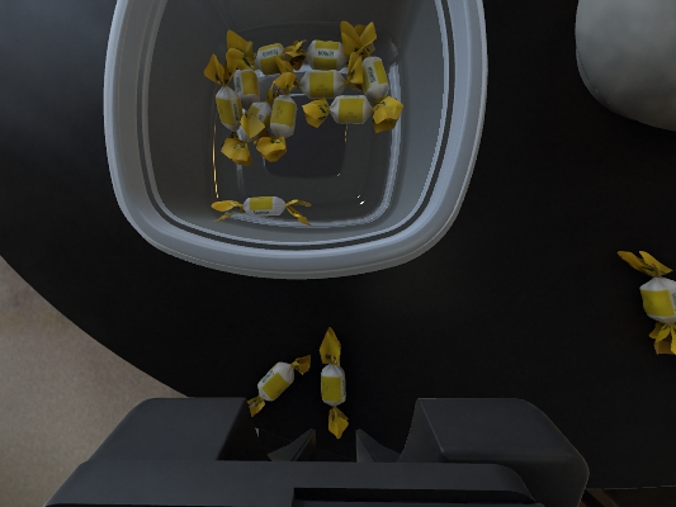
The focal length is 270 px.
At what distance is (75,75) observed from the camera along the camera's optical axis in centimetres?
18.6

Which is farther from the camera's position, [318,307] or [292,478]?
[318,307]

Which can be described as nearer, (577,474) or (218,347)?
(577,474)

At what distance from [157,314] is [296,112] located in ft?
0.544

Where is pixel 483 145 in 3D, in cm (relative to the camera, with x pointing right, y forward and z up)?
(9.1, 17.5, 6.8)

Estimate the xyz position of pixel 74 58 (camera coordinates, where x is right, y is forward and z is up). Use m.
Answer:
(-0.194, 0.186, 0.142)

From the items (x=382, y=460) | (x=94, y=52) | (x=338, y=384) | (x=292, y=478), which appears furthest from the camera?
(x=94, y=52)

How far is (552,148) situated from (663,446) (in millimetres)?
187

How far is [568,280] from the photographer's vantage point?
17.2 centimetres

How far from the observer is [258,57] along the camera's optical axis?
0.167 meters

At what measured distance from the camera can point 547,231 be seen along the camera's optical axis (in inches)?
6.81

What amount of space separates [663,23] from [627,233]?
0.361 ft

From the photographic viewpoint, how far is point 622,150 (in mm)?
172

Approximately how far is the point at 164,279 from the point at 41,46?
198mm

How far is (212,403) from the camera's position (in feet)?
0.145

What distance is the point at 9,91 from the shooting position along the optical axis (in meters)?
0.188

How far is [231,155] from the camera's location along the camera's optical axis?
163 millimetres
